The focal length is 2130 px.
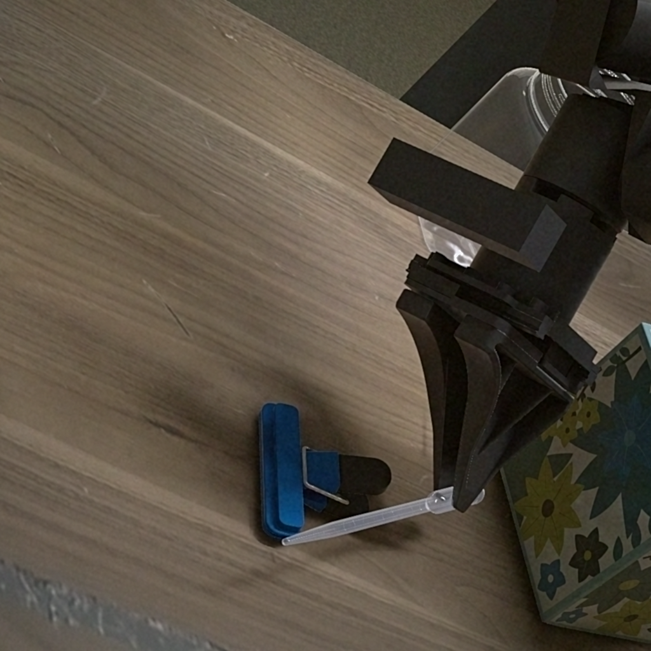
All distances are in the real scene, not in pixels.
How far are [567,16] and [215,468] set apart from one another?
0.277m

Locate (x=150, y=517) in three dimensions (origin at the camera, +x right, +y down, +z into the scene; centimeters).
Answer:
(-8.1, 8.9, 99.3)

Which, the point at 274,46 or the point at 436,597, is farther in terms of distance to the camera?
the point at 274,46

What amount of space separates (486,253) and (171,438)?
0.177 metres

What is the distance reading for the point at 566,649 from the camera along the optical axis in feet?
3.681

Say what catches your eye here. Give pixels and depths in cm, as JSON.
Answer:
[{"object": "clear plastic pipette", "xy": [436, 501], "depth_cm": 106.3}]

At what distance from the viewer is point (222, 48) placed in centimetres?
124.7

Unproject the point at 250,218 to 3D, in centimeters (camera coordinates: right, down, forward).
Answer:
(-4.1, -5.9, 116.9)

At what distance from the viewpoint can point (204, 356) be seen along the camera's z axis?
1081 mm

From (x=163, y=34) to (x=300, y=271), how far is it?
166 millimetres

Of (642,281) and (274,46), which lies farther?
(642,281)

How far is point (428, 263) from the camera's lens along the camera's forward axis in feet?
3.347

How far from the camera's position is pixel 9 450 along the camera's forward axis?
96.3 centimetres

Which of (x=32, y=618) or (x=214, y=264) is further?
(x=214, y=264)

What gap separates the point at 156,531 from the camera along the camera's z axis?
3.247 feet

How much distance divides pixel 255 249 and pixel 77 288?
0.448 ft

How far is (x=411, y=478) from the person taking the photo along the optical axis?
1125 mm

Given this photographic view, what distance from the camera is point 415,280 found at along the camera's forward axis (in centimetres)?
102.1
